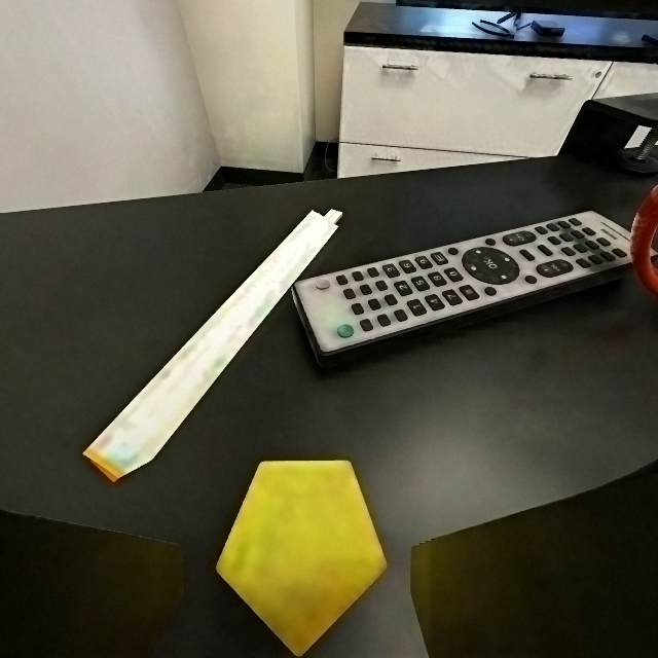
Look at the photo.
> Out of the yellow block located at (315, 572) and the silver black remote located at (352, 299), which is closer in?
The yellow block
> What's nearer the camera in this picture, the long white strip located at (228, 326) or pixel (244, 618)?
Pixel (244, 618)
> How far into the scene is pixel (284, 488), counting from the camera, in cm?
8.3 cm
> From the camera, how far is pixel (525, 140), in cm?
126.8 cm
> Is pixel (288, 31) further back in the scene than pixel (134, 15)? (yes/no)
Yes
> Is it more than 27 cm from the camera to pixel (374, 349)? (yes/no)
No
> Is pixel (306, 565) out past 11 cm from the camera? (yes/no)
No
